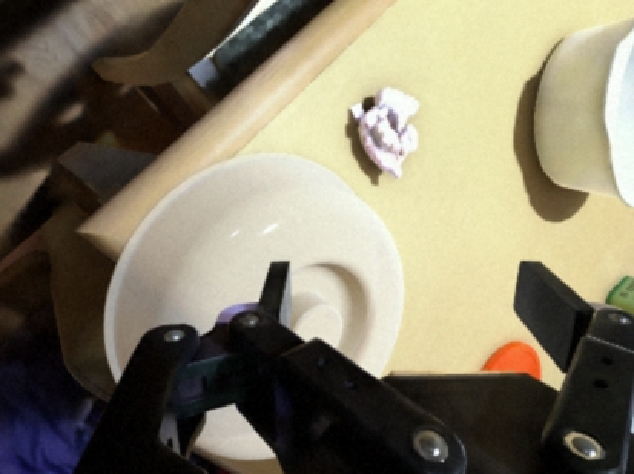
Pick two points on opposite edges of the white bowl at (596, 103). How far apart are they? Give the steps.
Physical span ~ 17.6 cm
Edge pixels: (596, 193), (631, 16)
Span in pixels = sqrt((631 - 596)**2 + (193 - 16)**2) = 180 px
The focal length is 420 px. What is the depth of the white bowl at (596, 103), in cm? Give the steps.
Depth = focal length * physical span / span in pixels = 420 * 17.6 / 180 = 41.1 cm
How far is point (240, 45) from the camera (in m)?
0.56
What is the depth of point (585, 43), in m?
0.42
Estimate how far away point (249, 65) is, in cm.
56.6
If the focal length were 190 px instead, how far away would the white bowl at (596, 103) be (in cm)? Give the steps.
Depth = focal length * physical span / span in pixels = 190 * 17.6 / 180 = 18.6 cm
